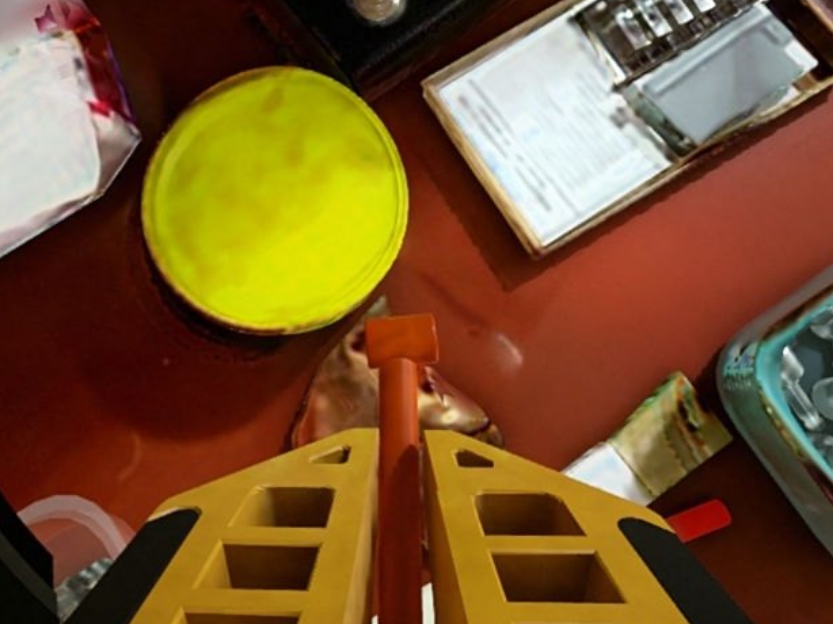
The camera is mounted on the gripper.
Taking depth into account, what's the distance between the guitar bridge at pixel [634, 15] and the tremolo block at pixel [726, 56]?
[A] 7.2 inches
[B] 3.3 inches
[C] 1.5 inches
[C]
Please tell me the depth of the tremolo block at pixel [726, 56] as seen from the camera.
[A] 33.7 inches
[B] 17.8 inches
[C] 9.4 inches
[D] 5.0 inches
[C]
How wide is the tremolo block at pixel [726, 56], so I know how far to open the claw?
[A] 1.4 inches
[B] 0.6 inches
[A]
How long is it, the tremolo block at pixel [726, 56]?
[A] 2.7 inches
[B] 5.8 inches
[A]
